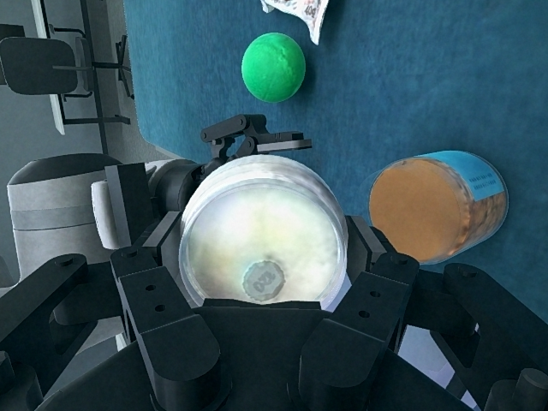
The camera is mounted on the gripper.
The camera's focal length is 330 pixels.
the spot at pixel 101,169 depth from viewpoint - 34.2 centimetres.
nearest pick (the green ball located at 274,76, the spot at pixel 126,383) - The spot at pixel 126,383.
depth reading for the spot at pixel 202,320 - 6.7 centimetres.
sensor-to-spot at pixel 493,174 distance - 20.9 centimetres.
distance the green ball located at 274,76 to the spot at pixel 101,169 - 20.3 centimetres.
